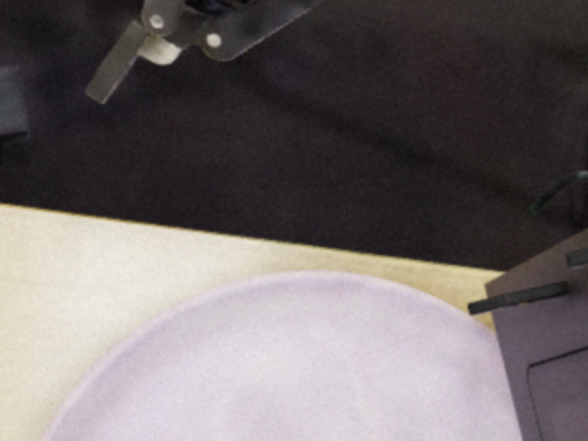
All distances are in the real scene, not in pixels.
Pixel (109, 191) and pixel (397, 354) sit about 35in from each other.
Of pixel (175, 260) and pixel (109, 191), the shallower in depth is pixel (175, 260).
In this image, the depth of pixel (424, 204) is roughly 60in.
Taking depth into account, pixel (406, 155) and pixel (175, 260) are 37in apart.
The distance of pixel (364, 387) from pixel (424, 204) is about 36in.
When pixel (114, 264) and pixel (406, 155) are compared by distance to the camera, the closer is pixel (114, 264).
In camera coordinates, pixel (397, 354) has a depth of 24in.
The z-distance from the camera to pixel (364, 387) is 24in.
